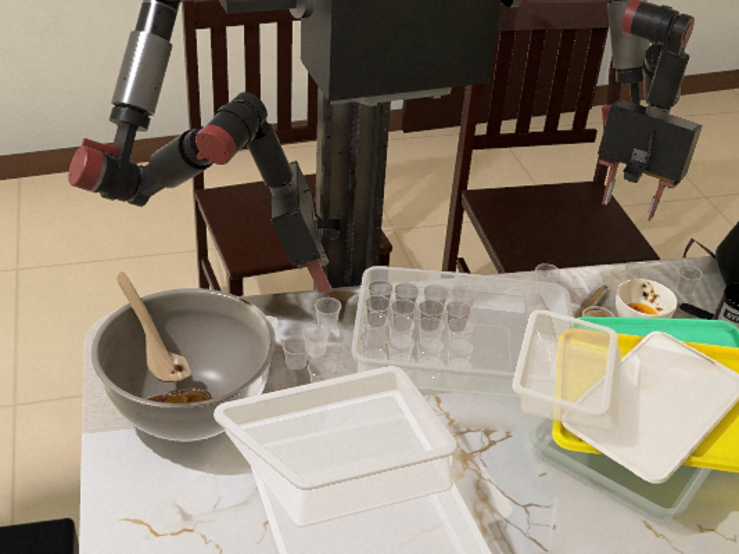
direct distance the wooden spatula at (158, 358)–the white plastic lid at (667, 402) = 0.74 meters
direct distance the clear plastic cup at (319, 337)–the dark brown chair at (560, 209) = 1.24 meters
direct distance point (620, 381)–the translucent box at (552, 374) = 0.10 meters
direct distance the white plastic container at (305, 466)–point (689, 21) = 0.86 meters
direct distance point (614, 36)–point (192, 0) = 1.09 meters
